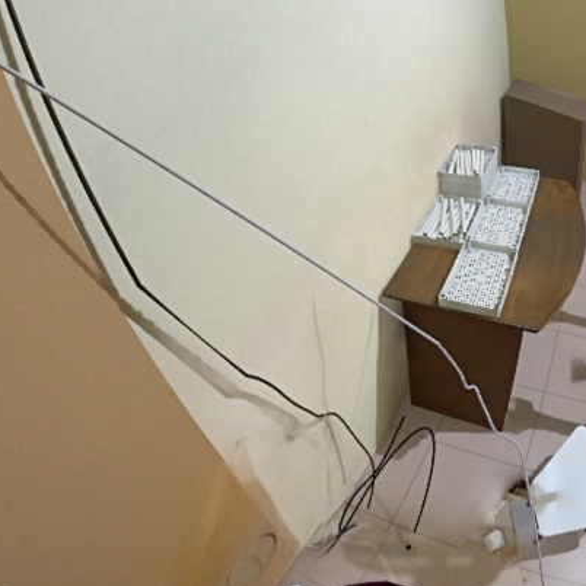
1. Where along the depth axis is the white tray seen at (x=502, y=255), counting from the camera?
1.42 metres
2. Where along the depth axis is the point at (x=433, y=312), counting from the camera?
1.48 metres
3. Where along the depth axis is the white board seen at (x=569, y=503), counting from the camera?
1.18 metres
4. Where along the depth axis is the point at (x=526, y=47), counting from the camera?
2.61 metres
